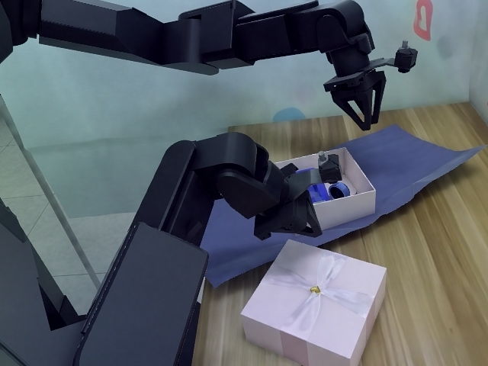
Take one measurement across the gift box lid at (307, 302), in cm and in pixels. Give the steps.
Actual span ≈ 16.5 cm
Endpoints: (259, 284), (372, 327)
Apparent span = √((372 − 259)² + (327 − 284)²) = 121 px
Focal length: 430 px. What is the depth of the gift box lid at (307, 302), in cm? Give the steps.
Depth = focal length × actual span / apparent span = 430 × 16.5 / 121 = 58.6 cm
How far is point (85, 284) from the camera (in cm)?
179.7
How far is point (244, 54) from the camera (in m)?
0.80
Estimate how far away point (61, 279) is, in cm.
184.4
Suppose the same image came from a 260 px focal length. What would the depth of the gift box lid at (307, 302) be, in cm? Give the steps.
Depth = focal length × actual span / apparent span = 260 × 16.5 / 121 = 35.5 cm
